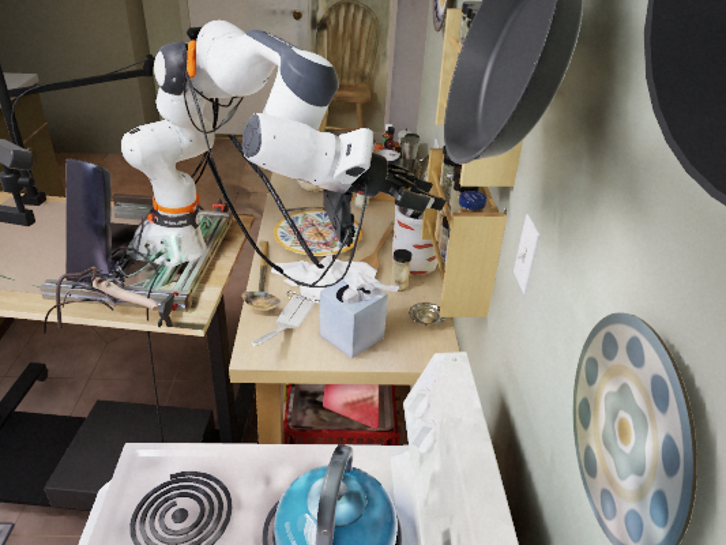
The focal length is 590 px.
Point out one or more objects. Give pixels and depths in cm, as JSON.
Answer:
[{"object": "wall spice rack", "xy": [482, 248], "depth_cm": 110.3}, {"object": "hanging pan", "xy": [527, 71], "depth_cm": 70.9}, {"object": "blue kettle", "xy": [365, 529], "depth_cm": 88.8}, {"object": "utensil", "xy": [264, 301], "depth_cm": 142.9}, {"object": "tissue box", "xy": [346, 309], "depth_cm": 129.8}]

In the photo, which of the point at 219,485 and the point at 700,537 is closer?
the point at 700,537

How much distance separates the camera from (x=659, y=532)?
516mm

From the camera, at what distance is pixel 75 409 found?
7.791 ft

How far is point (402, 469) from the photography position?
1107 mm

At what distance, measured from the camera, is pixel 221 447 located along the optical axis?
44.18 inches

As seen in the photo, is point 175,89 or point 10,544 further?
point 10,544

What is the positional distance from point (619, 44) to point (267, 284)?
1.109 m

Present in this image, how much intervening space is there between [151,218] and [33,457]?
109.9 centimetres

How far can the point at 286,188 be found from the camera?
2064 millimetres

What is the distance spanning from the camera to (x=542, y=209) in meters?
0.892

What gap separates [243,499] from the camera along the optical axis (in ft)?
3.408

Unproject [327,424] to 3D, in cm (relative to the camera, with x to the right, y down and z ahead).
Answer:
(-10.6, 45.4, 175.8)

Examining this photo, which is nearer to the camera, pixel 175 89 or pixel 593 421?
pixel 593 421

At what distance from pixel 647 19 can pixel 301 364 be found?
1061 mm

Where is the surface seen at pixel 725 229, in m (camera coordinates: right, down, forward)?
(0.290, -0.034, 0.478)

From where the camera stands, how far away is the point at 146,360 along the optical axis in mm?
2630

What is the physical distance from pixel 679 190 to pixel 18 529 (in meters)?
2.209
